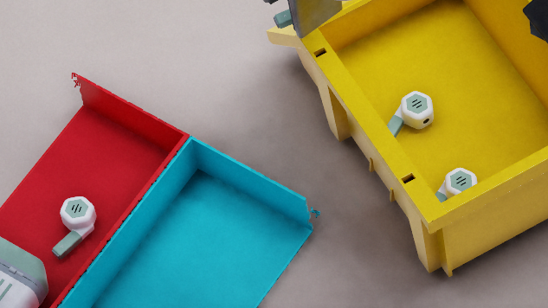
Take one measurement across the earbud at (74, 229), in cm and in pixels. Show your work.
True size ≈ 2.8 cm
Opposite edges: (70, 251), (81, 196)
Apparent size = √((81 − 70)² + (251 − 196)²) = 56 px
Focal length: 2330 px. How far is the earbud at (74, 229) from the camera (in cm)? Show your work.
Depth = focal length × true size ÷ apparent size = 2330 × 2.8 ÷ 56 = 116.5 cm
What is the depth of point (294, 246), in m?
1.162
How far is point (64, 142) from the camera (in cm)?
121.3
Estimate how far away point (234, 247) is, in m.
1.166
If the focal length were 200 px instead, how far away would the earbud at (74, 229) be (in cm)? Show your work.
Depth = focal length × true size ÷ apparent size = 200 × 2.8 ÷ 56 = 10.0 cm
